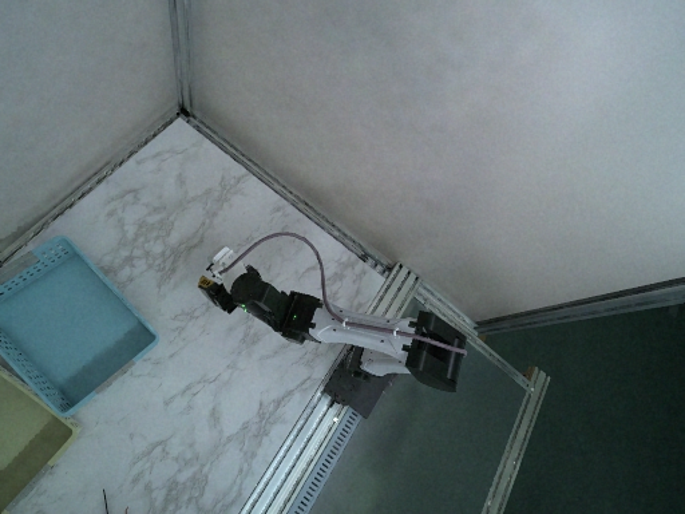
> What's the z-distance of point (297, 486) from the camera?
879 millimetres
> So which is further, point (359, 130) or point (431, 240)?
point (431, 240)
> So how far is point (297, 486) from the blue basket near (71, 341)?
576 millimetres
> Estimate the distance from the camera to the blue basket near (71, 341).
816 millimetres
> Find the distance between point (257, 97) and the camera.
916 millimetres
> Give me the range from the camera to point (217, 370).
892 millimetres
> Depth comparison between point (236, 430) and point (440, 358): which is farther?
point (236, 430)
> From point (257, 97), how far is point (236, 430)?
760 millimetres
